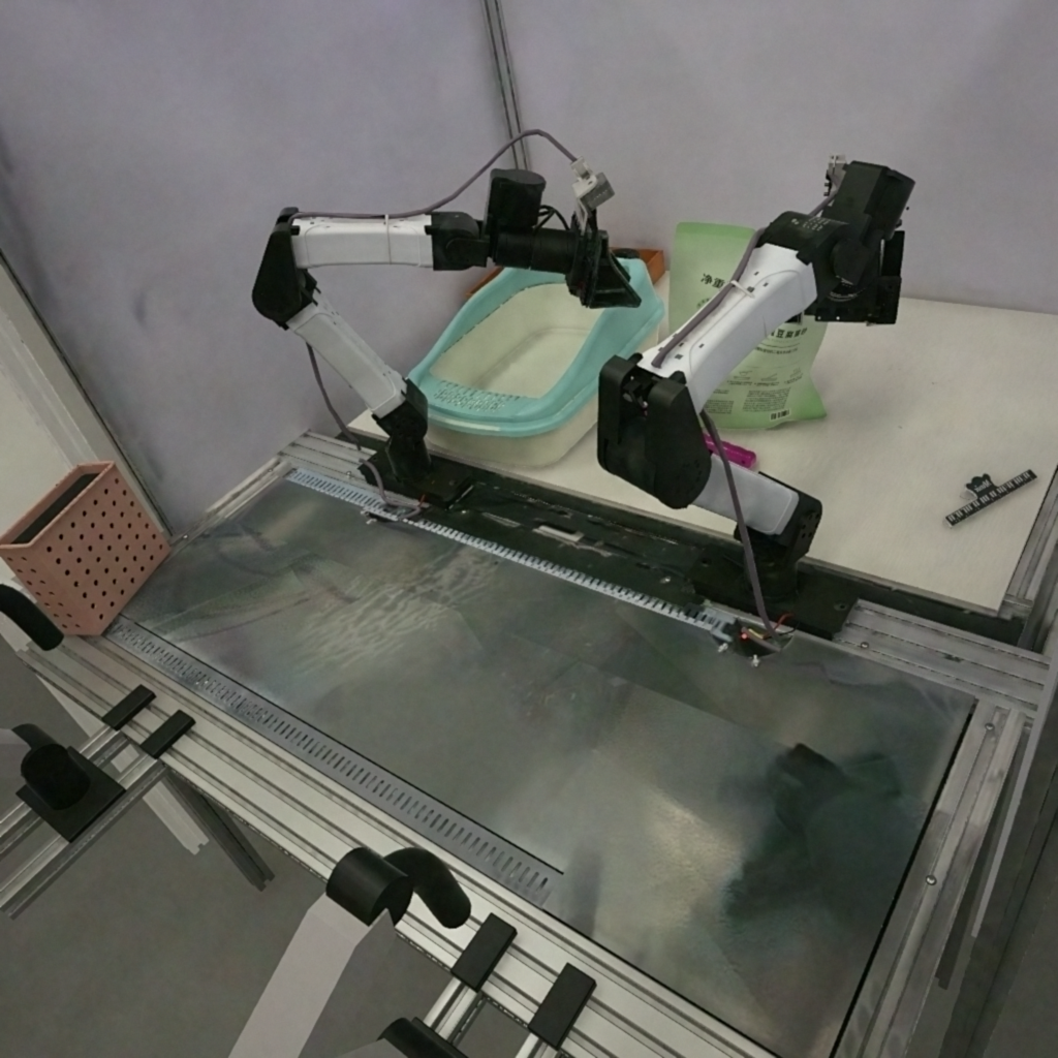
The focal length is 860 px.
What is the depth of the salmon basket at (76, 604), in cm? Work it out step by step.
Real size ≈ 20.3 cm
Edge pixels: (35, 599), (139, 502)
Size in the image = √((139 − 35)² + (599 − 502)²) = 142 px
Distance from the camera = focal length × real size / size in the image = 860 × 20.3 / 142 = 122.9 cm
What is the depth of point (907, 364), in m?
1.413
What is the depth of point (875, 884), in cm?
79.4
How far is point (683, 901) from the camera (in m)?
0.816
